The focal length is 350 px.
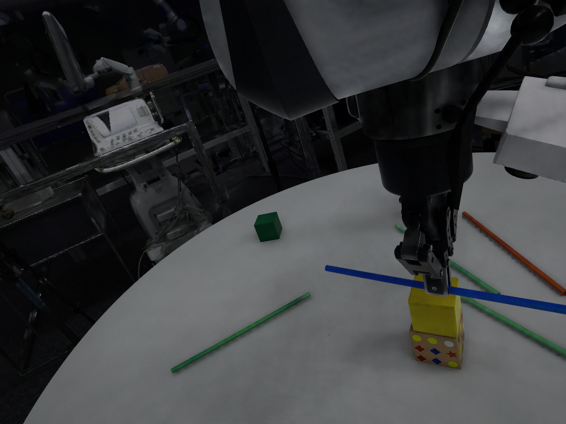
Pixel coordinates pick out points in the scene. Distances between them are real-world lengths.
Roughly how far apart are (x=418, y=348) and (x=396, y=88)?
337 mm

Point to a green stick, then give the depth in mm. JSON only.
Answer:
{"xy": [283, 308], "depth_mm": 606}

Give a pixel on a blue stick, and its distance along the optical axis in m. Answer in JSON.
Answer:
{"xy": [478, 295], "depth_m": 0.332}

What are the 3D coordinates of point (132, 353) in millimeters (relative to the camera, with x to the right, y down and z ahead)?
(-272, 256, 632)

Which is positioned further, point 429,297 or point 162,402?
point 162,402

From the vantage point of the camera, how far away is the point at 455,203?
16.4 centimetres

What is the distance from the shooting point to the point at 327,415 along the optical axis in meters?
0.43

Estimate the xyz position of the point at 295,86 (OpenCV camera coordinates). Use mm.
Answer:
(5, -53, 148)

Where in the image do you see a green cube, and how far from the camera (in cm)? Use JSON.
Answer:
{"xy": [269, 229], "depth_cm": 82.0}

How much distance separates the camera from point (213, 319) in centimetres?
64.7

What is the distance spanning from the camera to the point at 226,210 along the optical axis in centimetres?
205.9

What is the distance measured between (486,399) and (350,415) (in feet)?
0.50

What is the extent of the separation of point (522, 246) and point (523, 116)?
44.2cm

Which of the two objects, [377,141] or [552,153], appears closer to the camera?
[552,153]

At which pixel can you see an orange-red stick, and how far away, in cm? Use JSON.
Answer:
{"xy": [532, 266], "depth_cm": 51.9}

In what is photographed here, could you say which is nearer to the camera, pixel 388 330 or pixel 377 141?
pixel 377 141

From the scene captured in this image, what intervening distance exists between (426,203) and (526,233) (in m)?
0.44

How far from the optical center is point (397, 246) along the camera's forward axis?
0.29 meters

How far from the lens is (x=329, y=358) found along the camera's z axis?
0.50 meters

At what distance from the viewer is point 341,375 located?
0.47 meters

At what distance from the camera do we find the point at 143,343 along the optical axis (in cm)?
64.7
